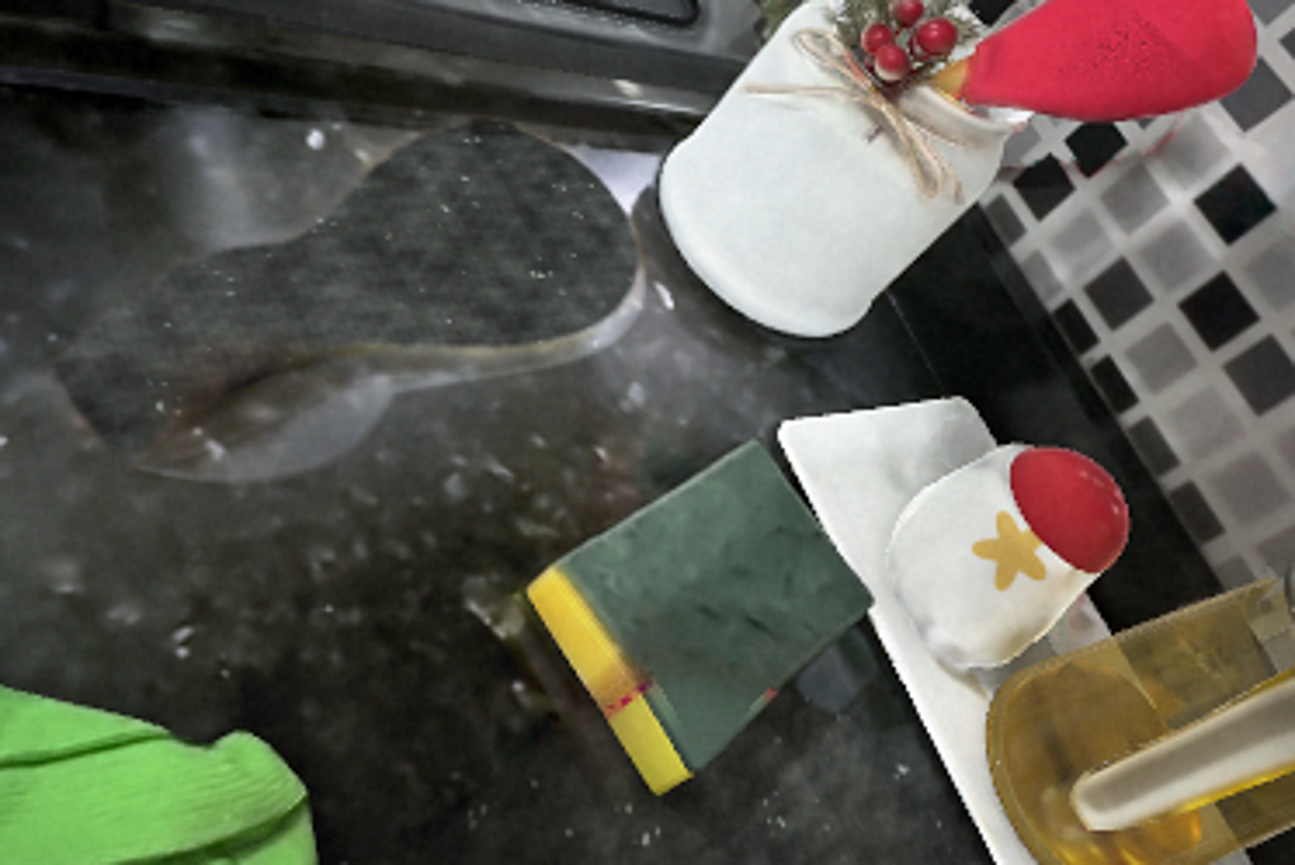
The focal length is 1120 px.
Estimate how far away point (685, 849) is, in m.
0.337
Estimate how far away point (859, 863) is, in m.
0.365
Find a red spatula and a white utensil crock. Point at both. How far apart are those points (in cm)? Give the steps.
Red spatula: at (1175, 46), depth ≈ 39.3 cm
White utensil crock: at (814, 182), depth ≈ 45.5 cm
Gap in the image plane ≈ 12.5 cm
Depth gap = 45.5 - 39.3 = 6.2 cm
Straight-line distance = sqrt(gap in the image plane^2 + depth gap^2) = sqrt(12.5^2 + 6.2^2) = 14.0 cm
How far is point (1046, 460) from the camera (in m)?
0.423
